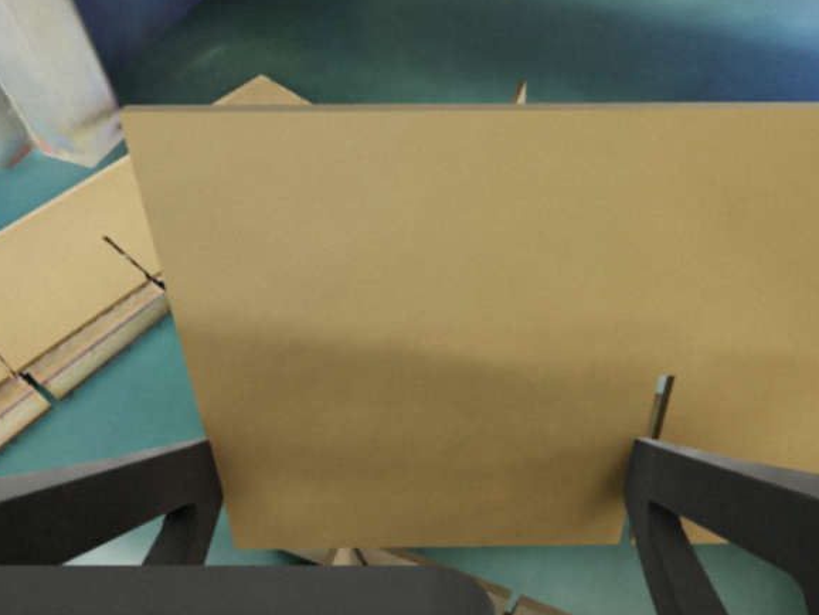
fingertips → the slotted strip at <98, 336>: 308 millimetres
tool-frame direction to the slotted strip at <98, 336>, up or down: down
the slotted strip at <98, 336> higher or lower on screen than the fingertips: higher
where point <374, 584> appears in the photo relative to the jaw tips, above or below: below
